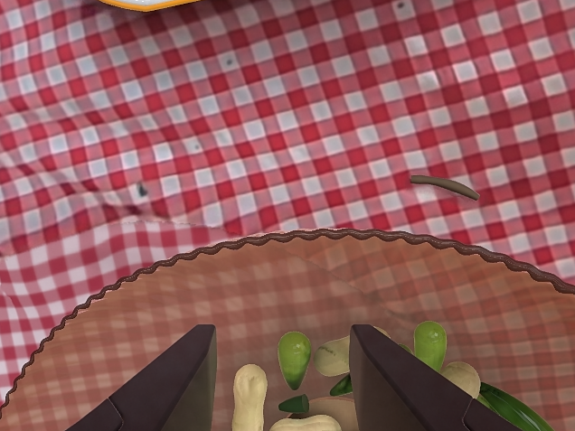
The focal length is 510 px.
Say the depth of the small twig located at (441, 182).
22.0 cm
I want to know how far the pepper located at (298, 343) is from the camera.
22.0 cm
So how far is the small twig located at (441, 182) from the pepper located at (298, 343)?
9.2 cm
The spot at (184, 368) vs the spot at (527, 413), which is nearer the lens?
The spot at (184, 368)
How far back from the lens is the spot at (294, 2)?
20.7 cm
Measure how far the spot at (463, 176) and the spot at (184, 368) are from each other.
16.8 cm
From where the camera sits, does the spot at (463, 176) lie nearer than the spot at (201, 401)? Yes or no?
No
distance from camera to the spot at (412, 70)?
21.1 cm
